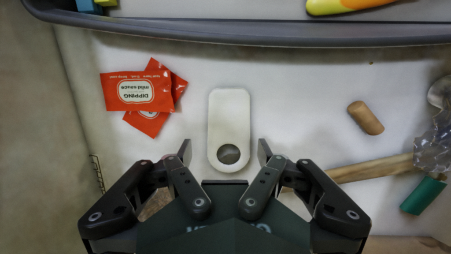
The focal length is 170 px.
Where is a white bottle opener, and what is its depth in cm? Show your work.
Pixel: (234, 121)
Endpoints: (228, 87), (228, 172)
Span in pixels = 172 - 87 = 85 px
Real span ≈ 10.1 cm
Distance from the camera = focal length * real span / span in pixels = 170 * 10.1 / 85 = 20.2 cm
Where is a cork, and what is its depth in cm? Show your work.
Pixel: (372, 126)
Endpoints: (352, 102), (378, 134)
Span in pixels = sqrt((378 - 352)^2 + (134 - 102)^2) = 41 px
Real span ≈ 4.4 cm
Distance from the camera = focal length * real span / span in pixels = 170 * 4.4 / 41 = 18.2 cm
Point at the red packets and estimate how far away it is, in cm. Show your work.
Pixel: (142, 96)
Endpoints: (136, 71), (137, 110)
Span in pixels = sqrt((137 - 136)^2 + (110 - 71)^2) = 39 px
Real span ≈ 4.0 cm
Distance from the camera = focal length * real span / span in pixels = 170 * 4.0 / 39 = 17.4 cm
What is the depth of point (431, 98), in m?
0.18
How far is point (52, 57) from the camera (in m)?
0.16
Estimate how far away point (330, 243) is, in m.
0.08
